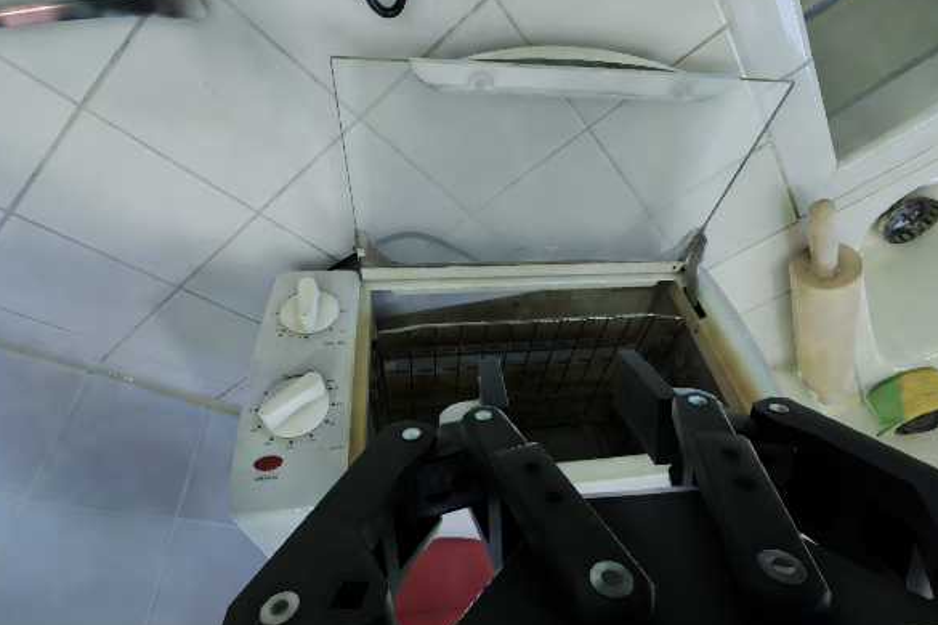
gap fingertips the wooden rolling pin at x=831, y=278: 39.8 cm
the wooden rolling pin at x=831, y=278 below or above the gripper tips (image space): Above
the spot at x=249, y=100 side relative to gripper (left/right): Left
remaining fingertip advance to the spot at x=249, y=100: 16.1 cm
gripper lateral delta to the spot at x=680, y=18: 10.3 cm right
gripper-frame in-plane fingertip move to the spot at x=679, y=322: 15.8 cm right, 6.0 cm down
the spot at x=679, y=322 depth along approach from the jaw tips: 22.3 cm
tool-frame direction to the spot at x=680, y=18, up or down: Up
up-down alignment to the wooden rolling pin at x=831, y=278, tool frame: 2.8 cm down
